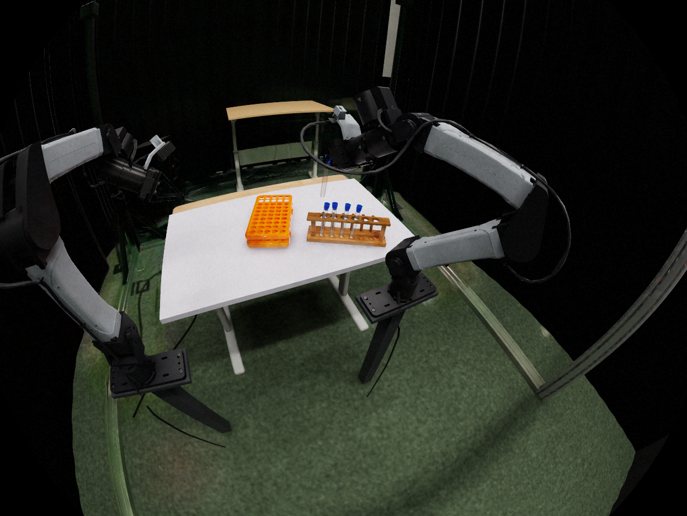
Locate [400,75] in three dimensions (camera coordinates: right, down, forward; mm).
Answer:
(402, -1288, 1443)

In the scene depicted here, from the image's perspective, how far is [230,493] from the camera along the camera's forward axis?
1.867ft

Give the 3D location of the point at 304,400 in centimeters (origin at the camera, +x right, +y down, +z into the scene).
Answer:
(-15.8, 57.8, 90.9)

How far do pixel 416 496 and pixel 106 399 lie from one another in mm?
1386

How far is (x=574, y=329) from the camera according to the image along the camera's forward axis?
1.03 m

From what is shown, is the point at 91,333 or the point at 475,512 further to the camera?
the point at 475,512

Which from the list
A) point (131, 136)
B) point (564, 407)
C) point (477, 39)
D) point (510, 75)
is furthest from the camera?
point (477, 39)

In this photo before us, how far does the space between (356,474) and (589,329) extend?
57.29 inches

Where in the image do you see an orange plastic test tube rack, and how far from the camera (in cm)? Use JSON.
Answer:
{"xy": [273, 217], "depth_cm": 74.7}

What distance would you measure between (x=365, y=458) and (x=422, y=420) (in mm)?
285

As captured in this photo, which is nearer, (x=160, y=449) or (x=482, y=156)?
(x=482, y=156)

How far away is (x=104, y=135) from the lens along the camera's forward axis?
266 millimetres

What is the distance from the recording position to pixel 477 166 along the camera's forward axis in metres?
0.33

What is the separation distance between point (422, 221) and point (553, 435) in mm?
1778

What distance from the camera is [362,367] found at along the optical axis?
3.033 feet

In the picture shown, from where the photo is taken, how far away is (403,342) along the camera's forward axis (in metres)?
1.16

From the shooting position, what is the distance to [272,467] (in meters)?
0.68

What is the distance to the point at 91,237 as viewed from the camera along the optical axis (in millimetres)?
1100
